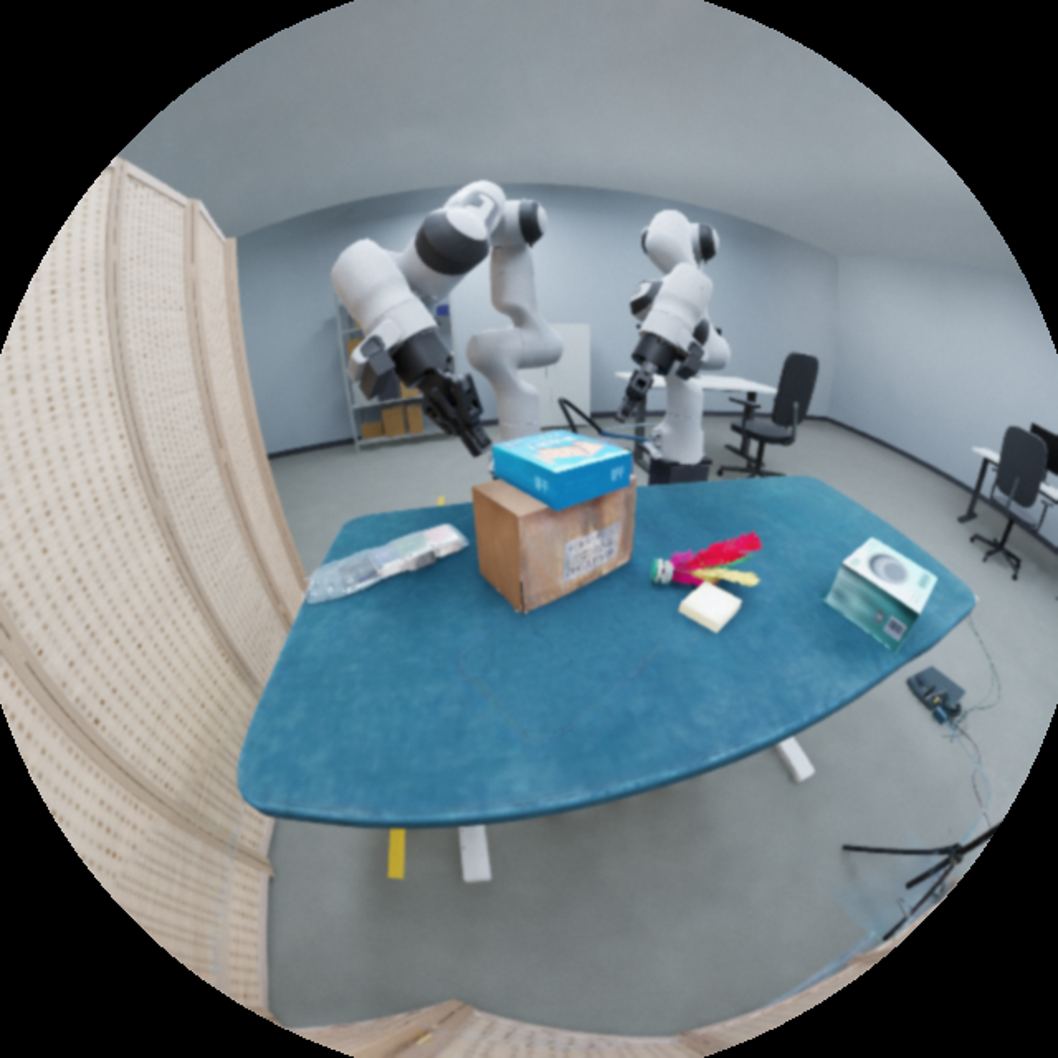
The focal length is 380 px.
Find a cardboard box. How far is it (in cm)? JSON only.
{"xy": [524, 523], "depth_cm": 48.9}
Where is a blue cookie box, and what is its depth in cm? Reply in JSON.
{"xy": [529, 467], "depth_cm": 51.3}
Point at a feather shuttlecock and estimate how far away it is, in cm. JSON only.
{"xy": [691, 572], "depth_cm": 57.1}
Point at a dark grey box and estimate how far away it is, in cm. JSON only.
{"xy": [919, 680], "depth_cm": 91.6}
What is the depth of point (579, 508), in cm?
53.5
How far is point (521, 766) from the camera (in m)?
0.342
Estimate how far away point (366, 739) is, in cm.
36.4
